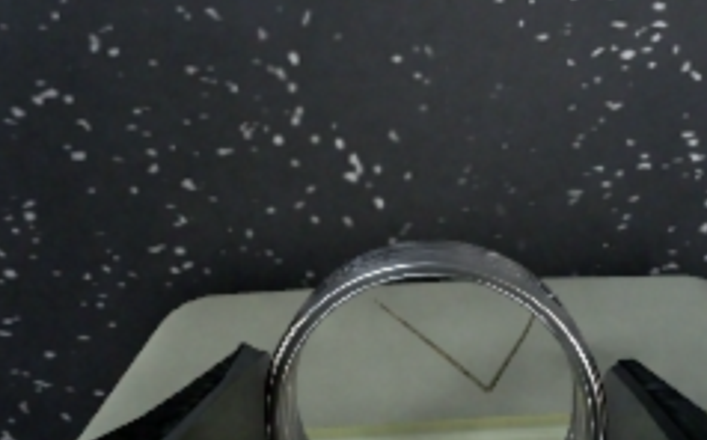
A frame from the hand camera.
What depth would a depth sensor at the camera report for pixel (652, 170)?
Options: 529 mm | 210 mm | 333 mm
333 mm
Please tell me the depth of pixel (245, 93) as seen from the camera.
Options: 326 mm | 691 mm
326 mm
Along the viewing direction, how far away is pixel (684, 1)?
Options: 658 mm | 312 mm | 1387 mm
312 mm
